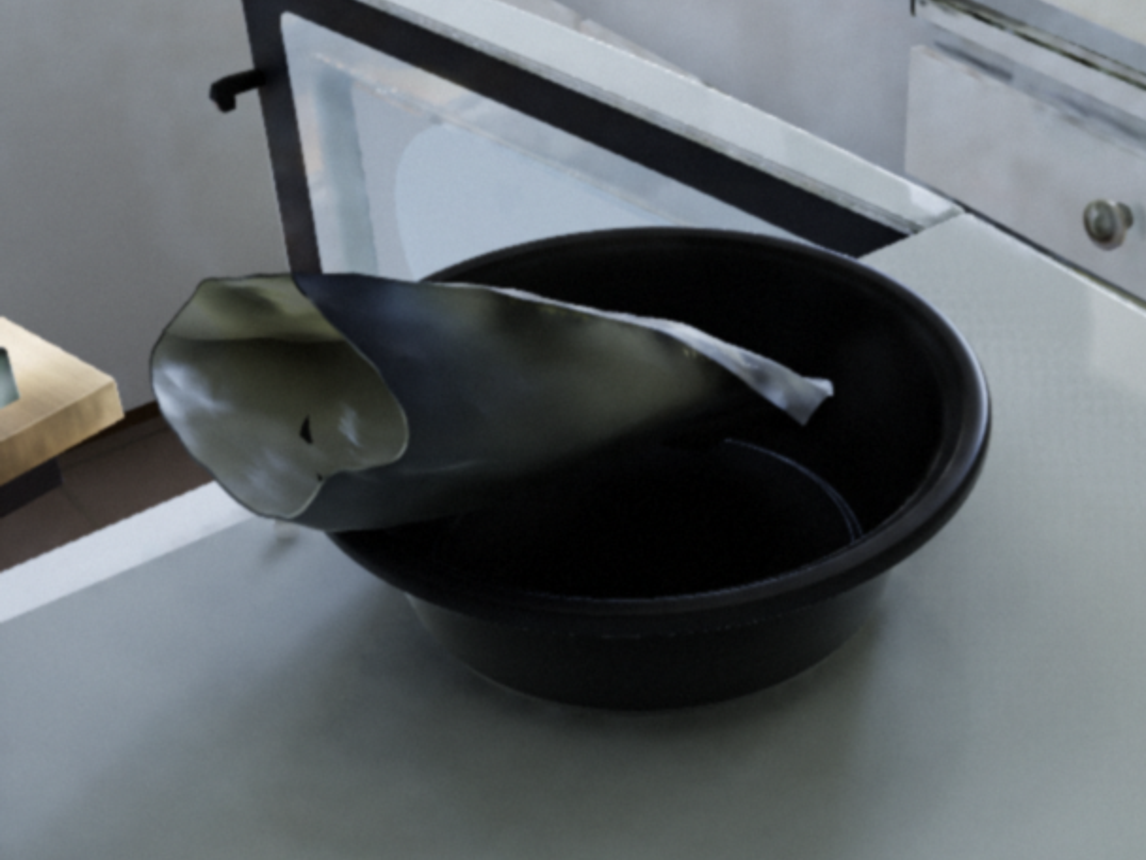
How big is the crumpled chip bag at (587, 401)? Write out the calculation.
True span ~ 16.6 cm
Endpoints: (156, 401), (821, 401)
Span in pixels = 821 - 156 = 665 px
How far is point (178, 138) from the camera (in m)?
2.247
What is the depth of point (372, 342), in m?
0.435
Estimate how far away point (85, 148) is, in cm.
218.2
